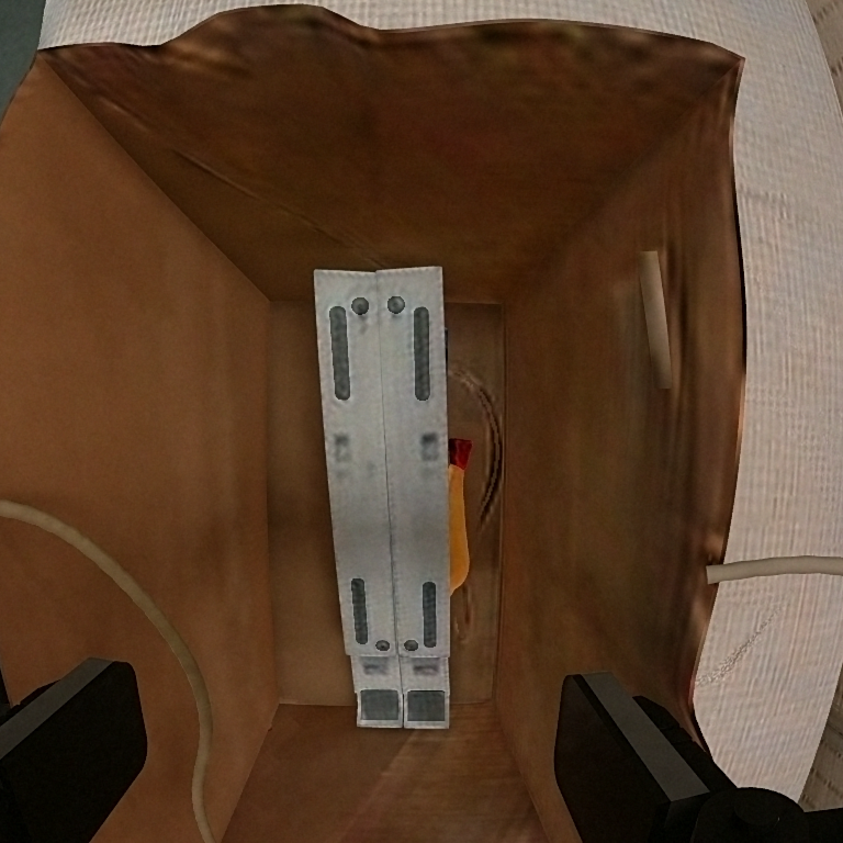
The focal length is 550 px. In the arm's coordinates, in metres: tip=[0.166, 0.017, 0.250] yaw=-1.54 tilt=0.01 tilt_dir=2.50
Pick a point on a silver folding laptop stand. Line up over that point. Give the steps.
Silver folding laptop stand: pixel (408, 563)
Where the gripper would land: (384, 509)
Offset right in the picture ≈ 0.013 m
Offset up in the picture ≈ -0.030 m
Picture right, in the arm's axes = (cos(yaw), sin(yaw)) = (cos(-1.54), sin(-1.54)) = (0.031, -1.000)
Picture up, in the arm's axes = (-sin(yaw), cos(yaw)) = (1.000, 0.031)
Move = offset right * picture right + offset up * picture up = 0.013 * (0.031, -1.000) + (-0.030) * (1.000, 0.031) = (-0.030, -0.014) m
Goal = tip + move = (0.166, 0.017) + (-0.030, -0.014) = (0.136, 0.003) m
Distance to move = sqrt((-0.030)^2 + (-0.014)^2) = 0.033 m
Lined up to begin with (within 0.02 m)? 0.033 >= 0.02, so no
